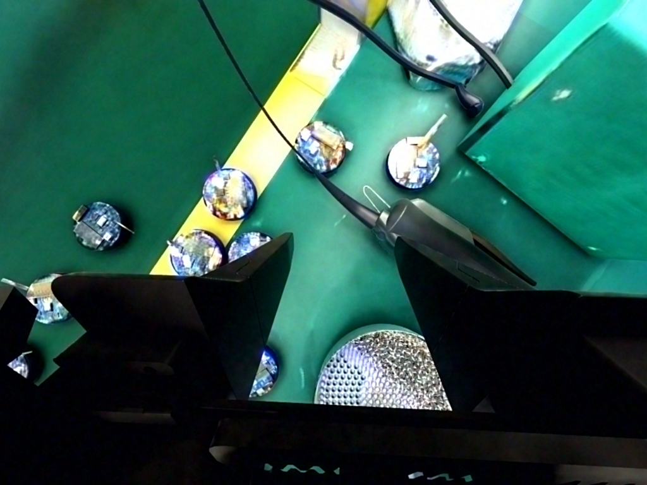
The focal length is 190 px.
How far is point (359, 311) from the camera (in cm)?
17.3
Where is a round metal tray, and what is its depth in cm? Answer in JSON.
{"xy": [364, 389], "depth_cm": 16.2}
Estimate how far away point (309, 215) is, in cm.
17.7
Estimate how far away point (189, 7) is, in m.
0.19
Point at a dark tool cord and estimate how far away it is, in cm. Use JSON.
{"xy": [346, 201], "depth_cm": 14.6}
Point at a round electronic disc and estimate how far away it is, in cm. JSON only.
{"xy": [423, 163], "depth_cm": 16.5}
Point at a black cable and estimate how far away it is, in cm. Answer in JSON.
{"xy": [503, 72], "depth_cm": 16.0}
